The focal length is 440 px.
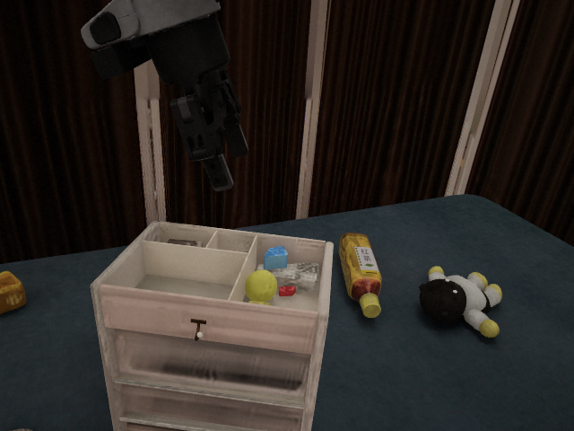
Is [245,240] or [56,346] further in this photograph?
[56,346]

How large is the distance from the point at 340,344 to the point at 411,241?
0.391 m

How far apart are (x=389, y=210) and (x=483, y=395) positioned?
57.5 centimetres

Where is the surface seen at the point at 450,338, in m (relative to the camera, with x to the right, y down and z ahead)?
(0.270, 0.202, 0.727)

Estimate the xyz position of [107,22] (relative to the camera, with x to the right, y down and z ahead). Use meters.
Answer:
(-0.166, -0.178, 0.407)

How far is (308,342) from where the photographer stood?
388mm

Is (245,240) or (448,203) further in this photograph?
(448,203)

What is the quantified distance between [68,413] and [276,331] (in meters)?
0.343

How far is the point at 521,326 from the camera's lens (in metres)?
0.767

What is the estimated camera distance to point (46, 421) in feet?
1.766

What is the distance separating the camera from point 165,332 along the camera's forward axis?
0.401 metres

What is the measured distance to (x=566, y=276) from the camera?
922 millimetres

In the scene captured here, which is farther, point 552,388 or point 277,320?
point 552,388

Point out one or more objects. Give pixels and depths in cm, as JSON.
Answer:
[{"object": "tea bottle", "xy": [355, 248], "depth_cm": 84.3}, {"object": "yellow ball", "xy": [259, 288], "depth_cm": 43.0}]

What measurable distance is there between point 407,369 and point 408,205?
1.945 feet

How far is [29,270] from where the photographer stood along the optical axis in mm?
799

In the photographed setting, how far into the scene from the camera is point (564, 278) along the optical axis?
35.92 inches

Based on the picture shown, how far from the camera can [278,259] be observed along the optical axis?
471 mm
